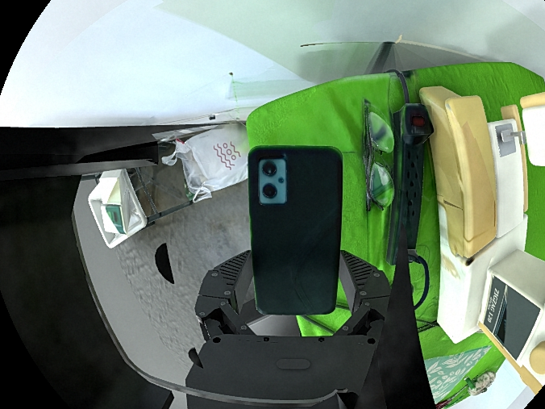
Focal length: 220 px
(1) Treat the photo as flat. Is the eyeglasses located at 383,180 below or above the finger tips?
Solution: above
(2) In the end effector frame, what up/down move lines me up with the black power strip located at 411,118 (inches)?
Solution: up by 6.1
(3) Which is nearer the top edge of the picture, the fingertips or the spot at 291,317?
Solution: the fingertips
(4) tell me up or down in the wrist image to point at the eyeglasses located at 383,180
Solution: up
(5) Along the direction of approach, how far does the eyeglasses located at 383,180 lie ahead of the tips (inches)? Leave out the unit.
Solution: 3.1
